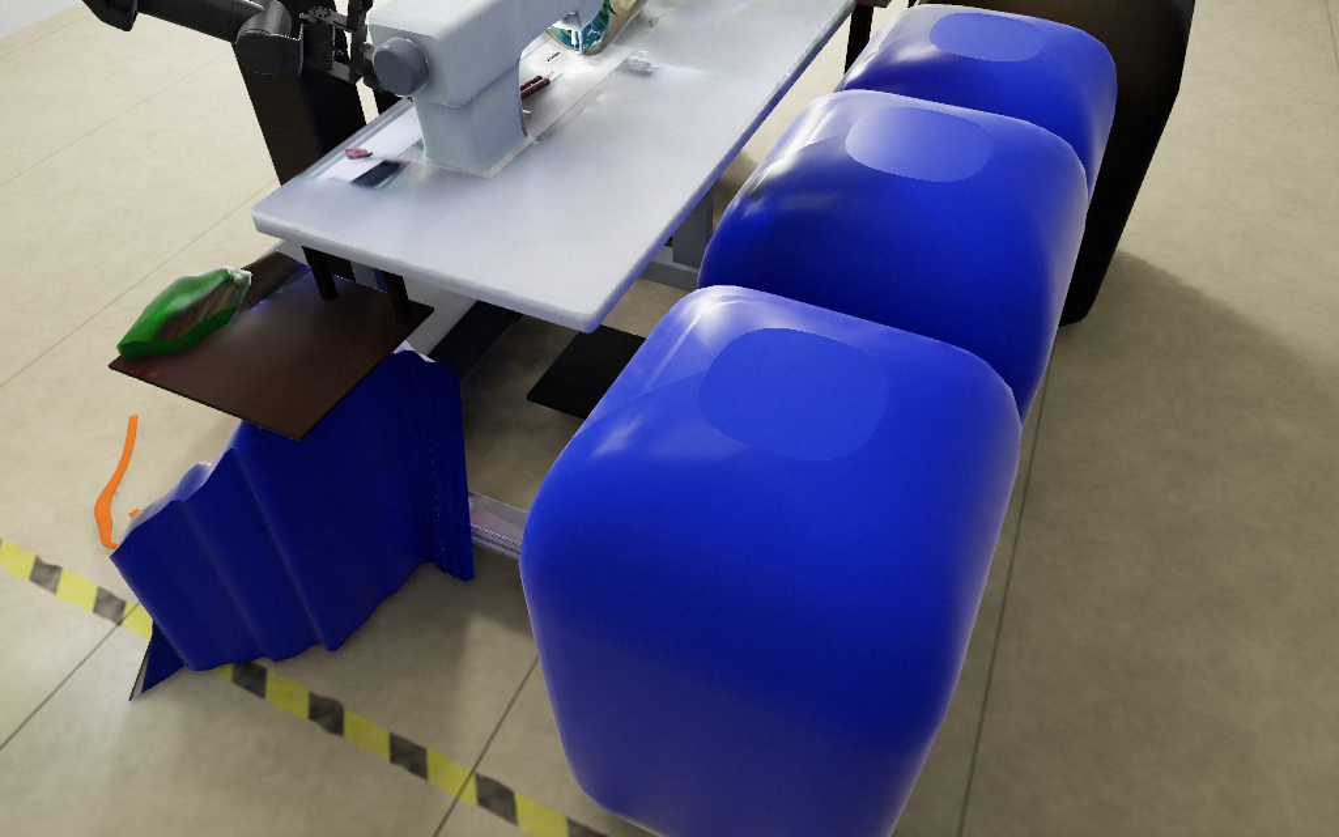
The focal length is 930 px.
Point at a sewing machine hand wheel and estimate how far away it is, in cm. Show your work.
Position in the image: (391, 62)
Endpoints: (380, 81), (422, 53)
Apparent size = sqrt((422 - 380)^2 + (81 - 53)^2) = 50 px
Real size: about 7.6 cm
Distance = focal length * real size / apparent size = 930 * 7.6 / 50 = 141.4 cm
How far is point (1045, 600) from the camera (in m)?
1.843
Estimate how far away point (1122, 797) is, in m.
1.569
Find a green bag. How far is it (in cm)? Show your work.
Position in the image: (213, 309)
Endpoints: (120, 354), (246, 271)
Apparent size = sqrt((246 - 120)^2 + (354 - 271)^2) = 151 px
Real size: about 22.5 cm
Distance = focal length * real size / apparent size = 930 * 22.5 / 151 = 138.6 cm
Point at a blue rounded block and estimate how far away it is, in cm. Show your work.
Position in the image: (770, 549)
Endpoints: (528, 511), (970, 636)
Apparent size = sqrt((970 - 528)^2 + (636 - 511)^2) = 459 px
Real size: about 48.1 cm
Distance = focal length * real size / apparent size = 930 * 48.1 / 459 = 97.5 cm
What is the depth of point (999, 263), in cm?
119.2
